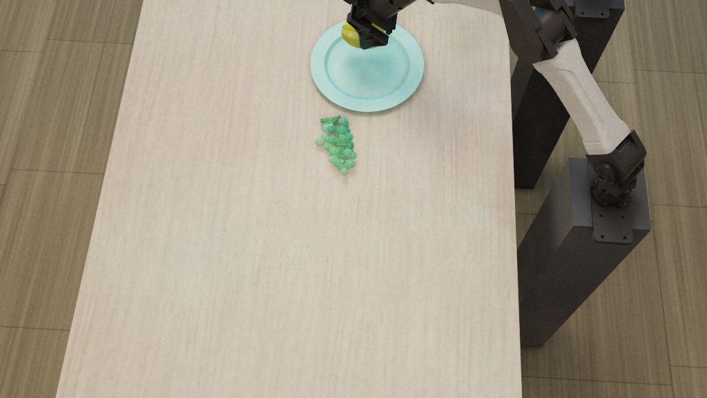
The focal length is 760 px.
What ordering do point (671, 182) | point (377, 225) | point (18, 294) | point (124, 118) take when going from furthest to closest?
point (671, 182)
point (18, 294)
point (124, 118)
point (377, 225)

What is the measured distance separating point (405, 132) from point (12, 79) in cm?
157.8

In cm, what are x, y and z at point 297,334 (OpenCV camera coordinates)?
(-10.4, 25.0, 139.4)

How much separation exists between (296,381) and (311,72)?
0.66m

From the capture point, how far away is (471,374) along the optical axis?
53.75 inches

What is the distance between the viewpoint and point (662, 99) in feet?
8.20

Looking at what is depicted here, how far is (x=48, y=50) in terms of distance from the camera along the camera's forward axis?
2.57 meters

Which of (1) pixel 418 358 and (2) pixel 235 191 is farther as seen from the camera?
(2) pixel 235 191

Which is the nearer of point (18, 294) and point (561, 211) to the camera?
point (561, 211)

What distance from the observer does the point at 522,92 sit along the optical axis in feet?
6.24

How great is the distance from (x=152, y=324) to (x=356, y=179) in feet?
1.58

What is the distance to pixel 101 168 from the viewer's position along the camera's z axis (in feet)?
7.80

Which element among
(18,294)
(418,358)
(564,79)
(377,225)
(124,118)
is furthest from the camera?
(18,294)

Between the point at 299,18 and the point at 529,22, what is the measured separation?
67.0 centimetres

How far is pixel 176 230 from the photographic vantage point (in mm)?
1480

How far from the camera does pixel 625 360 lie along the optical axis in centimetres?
213.0

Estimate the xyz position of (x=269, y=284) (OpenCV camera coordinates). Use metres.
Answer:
(-0.159, 0.162, 1.435)

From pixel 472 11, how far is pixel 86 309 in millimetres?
1039

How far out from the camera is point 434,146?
1.56 meters

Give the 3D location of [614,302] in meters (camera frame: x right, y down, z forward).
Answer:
(0.761, 0.303, 2.201)

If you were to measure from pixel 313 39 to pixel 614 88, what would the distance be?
127.2 cm

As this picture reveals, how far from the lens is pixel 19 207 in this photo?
2317mm

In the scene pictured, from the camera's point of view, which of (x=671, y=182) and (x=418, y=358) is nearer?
(x=418, y=358)
